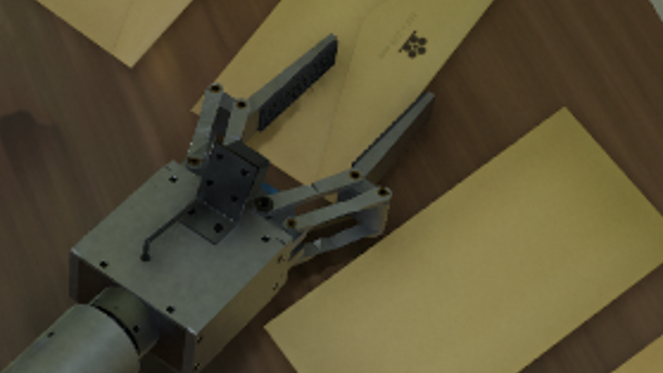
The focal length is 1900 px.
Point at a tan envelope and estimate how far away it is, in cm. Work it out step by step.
Pixel: (402, 295)
Endpoints: (418, 211), (532, 362)
Span in the image = √((532 − 418)² + (362 − 211)²) = 189 px
Real span ≈ 10.8 cm
Distance = focal length × real span ÷ span in the image = 1900 × 10.8 ÷ 189 = 108.6 cm
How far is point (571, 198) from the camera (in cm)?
105.9
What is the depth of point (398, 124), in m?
1.06
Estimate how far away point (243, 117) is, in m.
1.04
